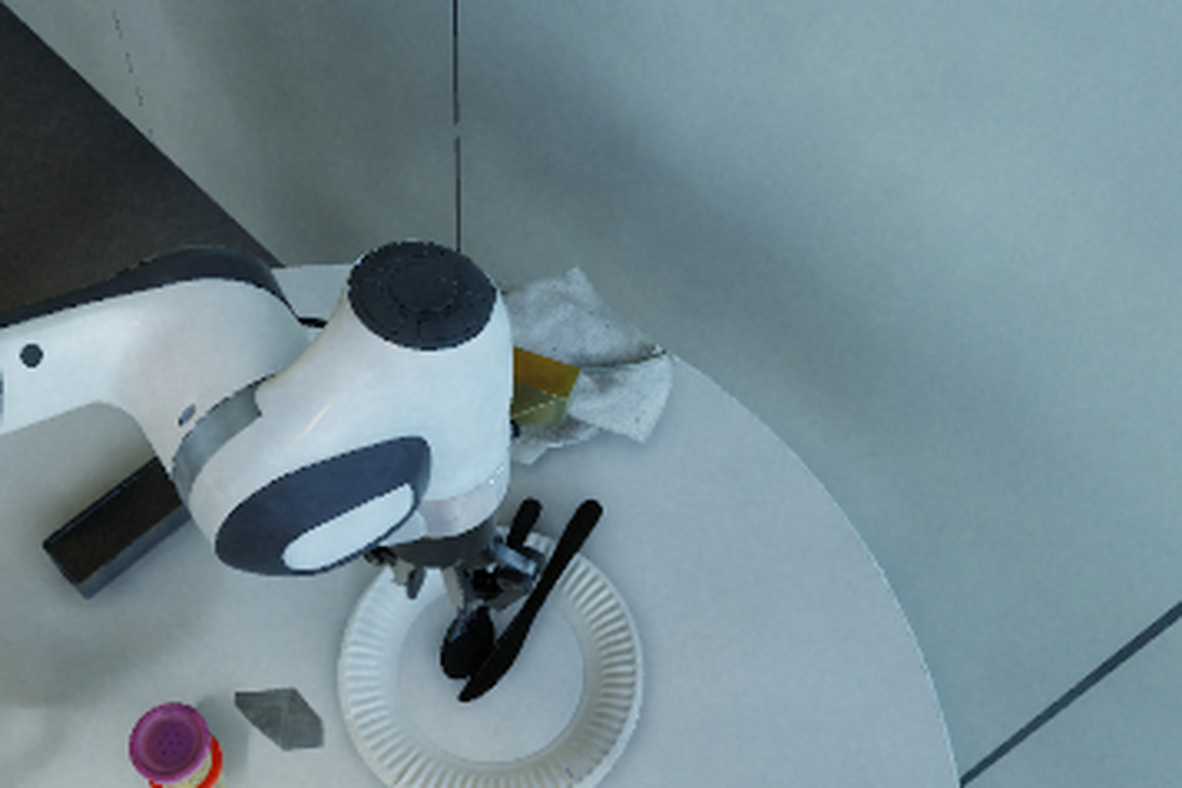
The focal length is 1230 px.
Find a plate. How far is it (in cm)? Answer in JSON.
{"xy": [577, 663], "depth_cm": 92.9}
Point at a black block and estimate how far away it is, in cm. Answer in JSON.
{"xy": [117, 538], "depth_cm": 95.2}
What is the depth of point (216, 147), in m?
2.391
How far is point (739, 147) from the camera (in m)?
1.221
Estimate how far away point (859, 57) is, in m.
1.037
